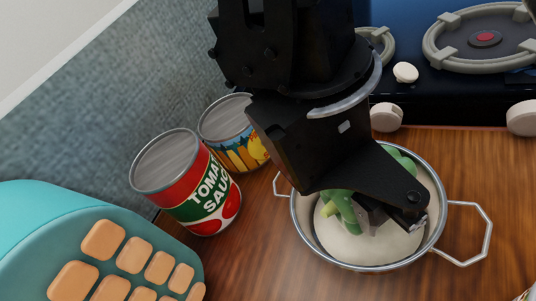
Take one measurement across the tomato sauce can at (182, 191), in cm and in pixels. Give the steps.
True size: about 6.1 cm
Opposite edges: (167, 213), (211, 153)
Size in pixels = sqrt((211 - 167)^2 + (213 - 153)^2) = 74 px
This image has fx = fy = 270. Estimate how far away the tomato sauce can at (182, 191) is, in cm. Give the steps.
Depth = focal length * true size / size in pixels = 270 * 6.1 / 74 = 22.3 cm
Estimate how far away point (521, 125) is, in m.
0.192
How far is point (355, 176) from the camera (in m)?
0.128
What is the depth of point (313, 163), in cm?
12.2
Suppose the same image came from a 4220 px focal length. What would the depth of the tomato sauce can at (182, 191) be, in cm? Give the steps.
Depth = focal length * true size / size in pixels = 4220 * 6.1 / 74 = 347.9 cm
